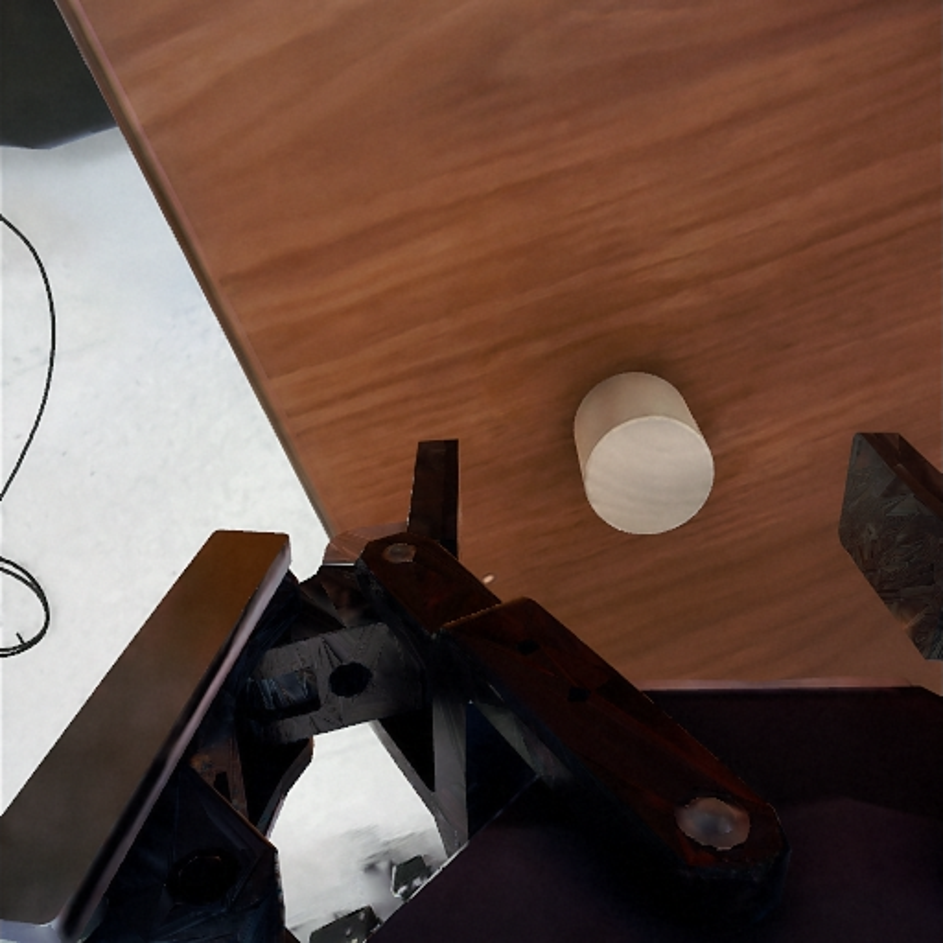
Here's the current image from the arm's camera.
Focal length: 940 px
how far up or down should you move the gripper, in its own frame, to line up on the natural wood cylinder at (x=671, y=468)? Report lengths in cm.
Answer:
The gripper should go 1.4 cm down.
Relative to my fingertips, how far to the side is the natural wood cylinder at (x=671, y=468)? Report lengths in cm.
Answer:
1.2 cm right, more or less.
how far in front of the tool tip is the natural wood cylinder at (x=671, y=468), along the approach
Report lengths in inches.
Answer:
About 1.2 in.
